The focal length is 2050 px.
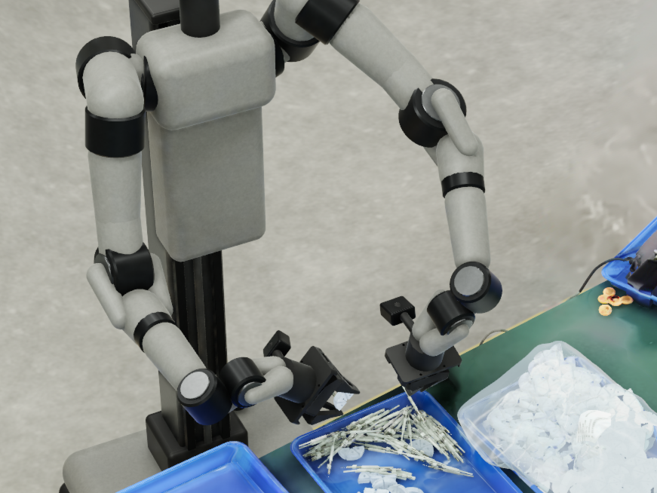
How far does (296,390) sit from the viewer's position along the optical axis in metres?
2.94

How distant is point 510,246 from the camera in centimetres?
463.8

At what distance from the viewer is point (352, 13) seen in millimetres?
3066

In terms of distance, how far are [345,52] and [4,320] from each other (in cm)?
161.2

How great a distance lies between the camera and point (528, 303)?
14.711 ft

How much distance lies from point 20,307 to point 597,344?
160.1cm

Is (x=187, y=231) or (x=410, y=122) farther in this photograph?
(x=187, y=231)

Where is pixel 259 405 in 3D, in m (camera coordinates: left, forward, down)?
(0.134, 3.963, 0.307)

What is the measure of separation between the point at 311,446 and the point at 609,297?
60.6 cm

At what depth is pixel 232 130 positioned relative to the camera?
3.20 m

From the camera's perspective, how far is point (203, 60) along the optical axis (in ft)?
10.06

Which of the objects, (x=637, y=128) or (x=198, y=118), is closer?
(x=198, y=118)

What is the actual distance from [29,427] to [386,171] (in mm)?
1145

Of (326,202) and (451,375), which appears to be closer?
(451,375)

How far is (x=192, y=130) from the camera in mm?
3167

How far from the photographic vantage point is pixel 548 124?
5.01m

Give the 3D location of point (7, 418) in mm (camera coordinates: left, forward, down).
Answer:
(657, 4208, 353)
